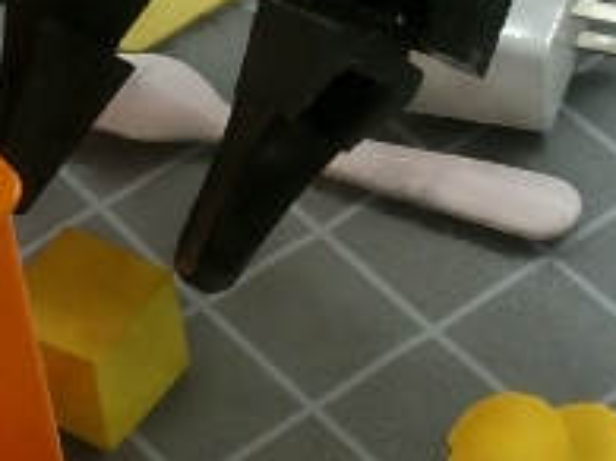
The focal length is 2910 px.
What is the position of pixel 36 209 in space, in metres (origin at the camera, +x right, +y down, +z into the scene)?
(-0.073, -0.006, 0.787)

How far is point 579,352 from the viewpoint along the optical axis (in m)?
0.732

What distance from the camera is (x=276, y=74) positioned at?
0.675 meters

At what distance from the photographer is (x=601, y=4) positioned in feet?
2.591

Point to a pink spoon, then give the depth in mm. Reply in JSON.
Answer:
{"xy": [488, 200], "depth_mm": 763}

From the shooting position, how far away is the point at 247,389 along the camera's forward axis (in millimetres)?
735

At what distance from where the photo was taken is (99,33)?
73.6cm

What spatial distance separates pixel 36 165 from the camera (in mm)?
725

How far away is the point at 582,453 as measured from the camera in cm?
68.2

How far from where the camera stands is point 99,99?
0.735 m
